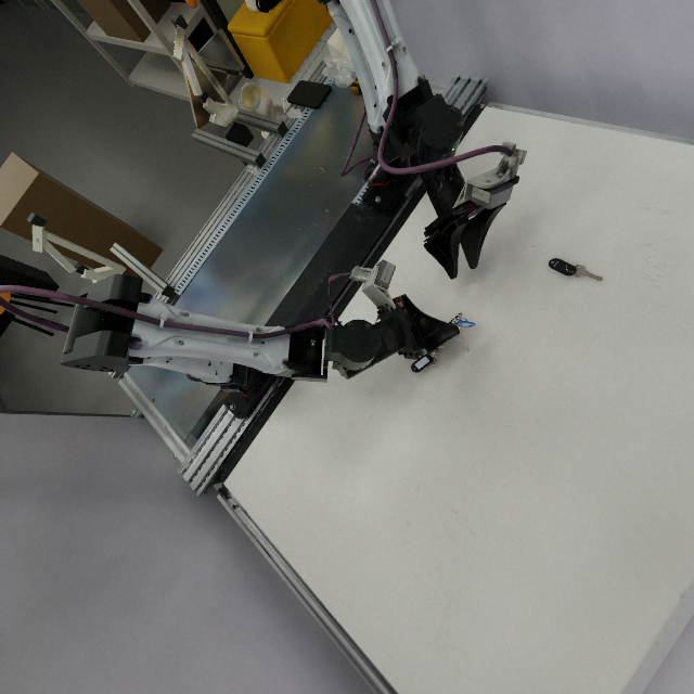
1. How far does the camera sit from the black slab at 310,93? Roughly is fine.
36 inches
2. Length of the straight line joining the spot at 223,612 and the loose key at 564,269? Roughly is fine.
34 inches
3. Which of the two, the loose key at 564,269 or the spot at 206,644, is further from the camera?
the loose key at 564,269
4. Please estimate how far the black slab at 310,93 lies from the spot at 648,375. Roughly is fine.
44 inches
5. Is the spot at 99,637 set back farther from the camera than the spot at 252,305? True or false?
false
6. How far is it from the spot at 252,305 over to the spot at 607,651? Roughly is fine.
36 inches
